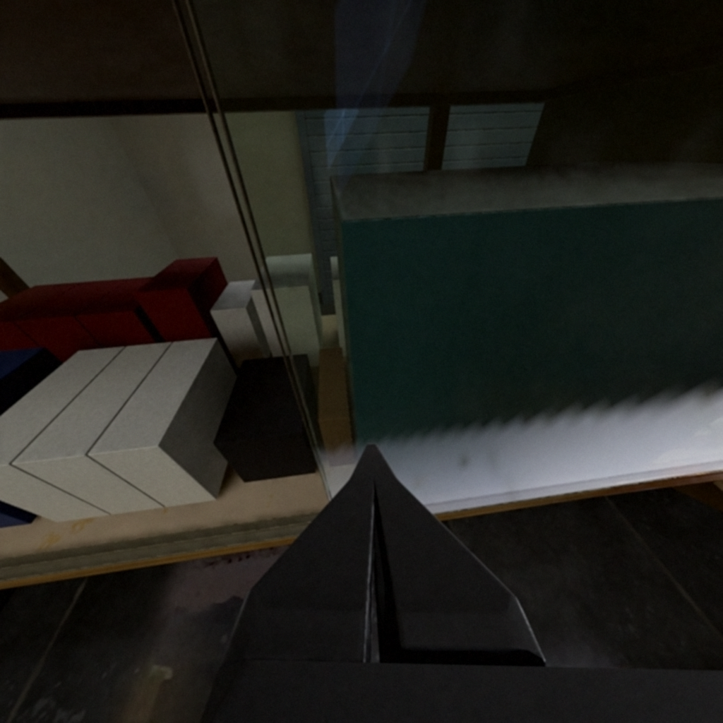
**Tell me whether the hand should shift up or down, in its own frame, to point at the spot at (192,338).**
down

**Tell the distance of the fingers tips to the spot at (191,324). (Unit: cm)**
about 43.1 cm

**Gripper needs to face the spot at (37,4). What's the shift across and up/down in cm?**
left by 17.6 cm and up by 20.8 cm

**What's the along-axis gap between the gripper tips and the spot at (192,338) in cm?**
about 32.1 cm

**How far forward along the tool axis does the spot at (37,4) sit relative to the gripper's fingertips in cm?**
about 9.5 cm

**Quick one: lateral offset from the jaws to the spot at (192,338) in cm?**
left by 30.7 cm

